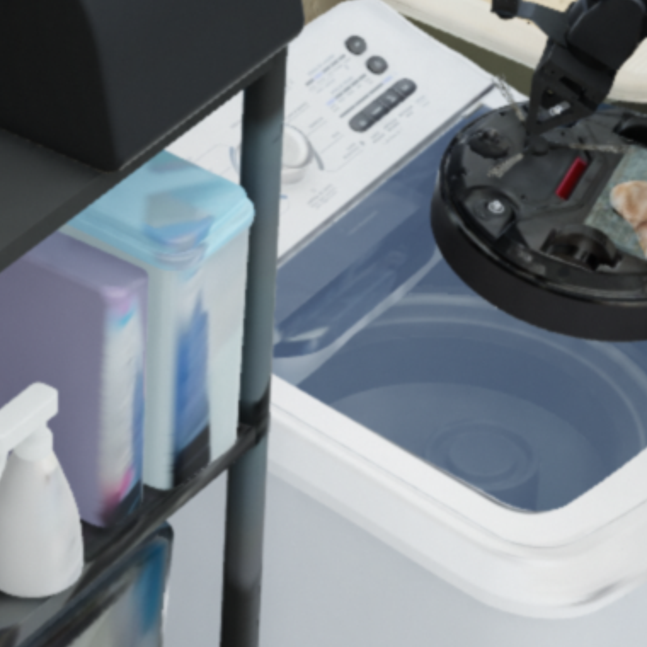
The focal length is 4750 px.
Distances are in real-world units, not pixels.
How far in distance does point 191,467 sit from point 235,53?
42.4cm

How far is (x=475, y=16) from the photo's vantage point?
15.776 feet

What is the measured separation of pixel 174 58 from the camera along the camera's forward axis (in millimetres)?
3827

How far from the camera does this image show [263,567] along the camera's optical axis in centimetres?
440.4

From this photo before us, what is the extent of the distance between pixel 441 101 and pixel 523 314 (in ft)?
1.09

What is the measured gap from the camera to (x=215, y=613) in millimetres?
4472

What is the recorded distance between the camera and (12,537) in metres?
3.98

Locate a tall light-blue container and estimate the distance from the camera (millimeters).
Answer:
(184,370), 4059 millimeters

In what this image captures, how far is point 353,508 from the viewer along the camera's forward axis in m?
4.29

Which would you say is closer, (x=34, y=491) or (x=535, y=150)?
(x=34, y=491)

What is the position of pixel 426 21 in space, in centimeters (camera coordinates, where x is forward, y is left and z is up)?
(481.8, -10.4, 30.6)

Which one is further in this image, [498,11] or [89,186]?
[498,11]

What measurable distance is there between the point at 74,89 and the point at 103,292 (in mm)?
245

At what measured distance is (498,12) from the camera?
4.40 m

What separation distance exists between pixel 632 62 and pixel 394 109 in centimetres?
38.2

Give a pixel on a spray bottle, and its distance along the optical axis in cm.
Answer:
(33, 479), 395.7 cm

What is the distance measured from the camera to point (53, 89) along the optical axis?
379.7 cm

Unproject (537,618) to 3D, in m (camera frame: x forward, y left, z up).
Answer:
(4.246, -0.191, -0.265)
